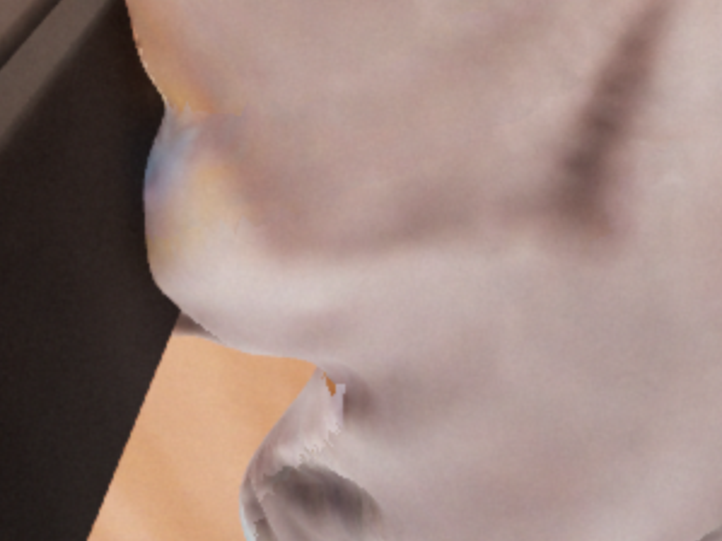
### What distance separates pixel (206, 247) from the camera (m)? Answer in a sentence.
Pixel (206, 247) is at a depth of 0.068 metres.

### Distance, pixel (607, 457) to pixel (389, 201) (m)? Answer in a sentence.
The distance separating pixel (607, 457) and pixel (389, 201) is roughly 0.018 metres.

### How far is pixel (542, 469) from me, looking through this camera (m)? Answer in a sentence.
From where the picture was taken, pixel (542, 469) is about 0.063 metres away.

